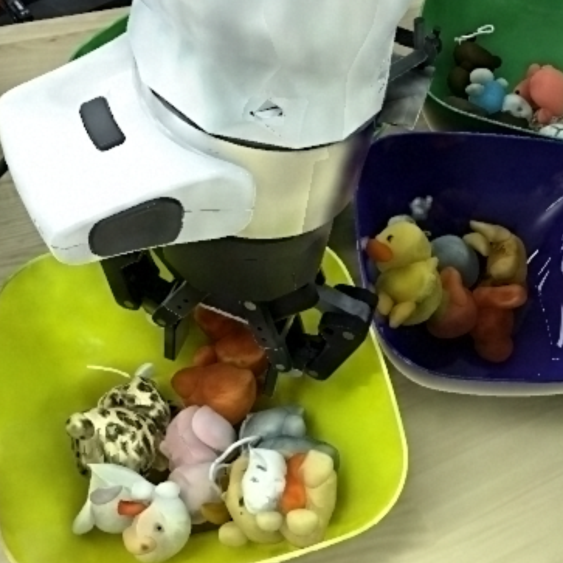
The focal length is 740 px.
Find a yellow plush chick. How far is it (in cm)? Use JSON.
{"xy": [400, 239], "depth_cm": 47.2}
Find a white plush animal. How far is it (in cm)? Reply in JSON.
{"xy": [151, 526], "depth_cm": 36.3}
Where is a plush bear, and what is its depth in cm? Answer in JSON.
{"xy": [493, 101], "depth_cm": 61.4}
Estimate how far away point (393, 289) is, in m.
0.464
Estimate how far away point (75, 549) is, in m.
0.369
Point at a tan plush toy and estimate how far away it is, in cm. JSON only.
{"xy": [272, 506], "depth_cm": 36.7}
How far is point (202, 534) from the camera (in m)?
0.413
